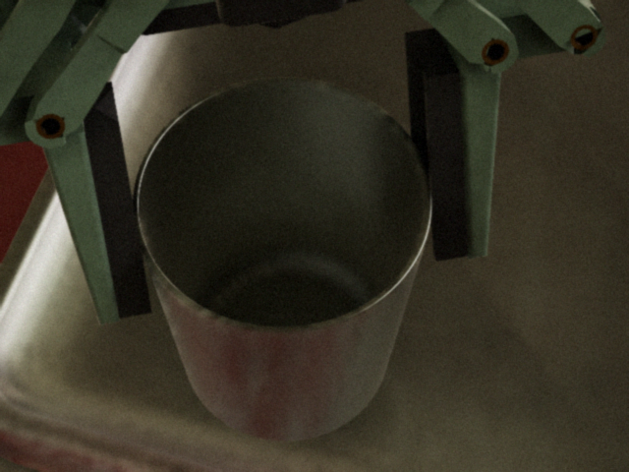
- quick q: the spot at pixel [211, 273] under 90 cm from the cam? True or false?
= true
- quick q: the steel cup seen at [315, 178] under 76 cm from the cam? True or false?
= true
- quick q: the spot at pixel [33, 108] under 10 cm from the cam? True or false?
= false
